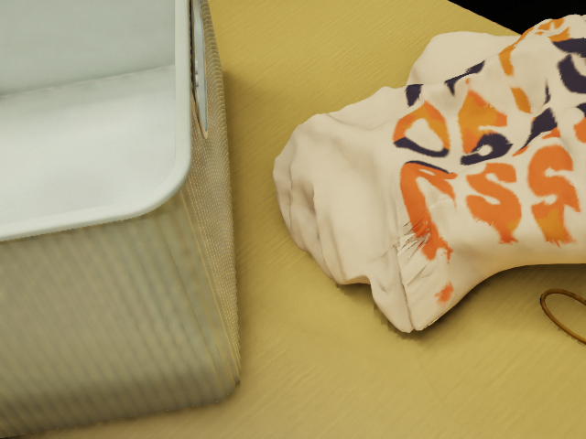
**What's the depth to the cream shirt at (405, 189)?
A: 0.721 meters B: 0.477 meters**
B: 0.477 meters

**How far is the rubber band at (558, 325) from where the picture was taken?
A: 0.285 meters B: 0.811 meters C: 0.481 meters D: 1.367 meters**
C: 0.481 meters

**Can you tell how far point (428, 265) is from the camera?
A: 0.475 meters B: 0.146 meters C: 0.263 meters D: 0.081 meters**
A: 0.475 meters

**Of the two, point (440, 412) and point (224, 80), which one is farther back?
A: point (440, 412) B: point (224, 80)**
B: point (224, 80)

